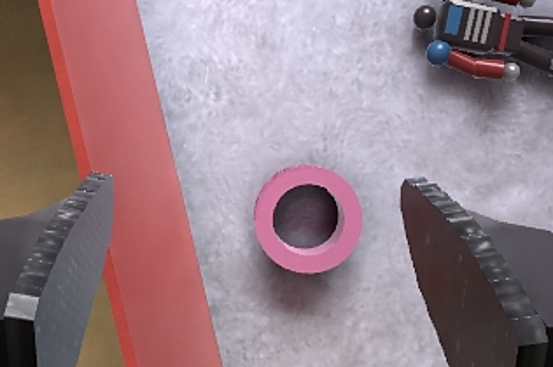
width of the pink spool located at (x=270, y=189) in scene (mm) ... 42
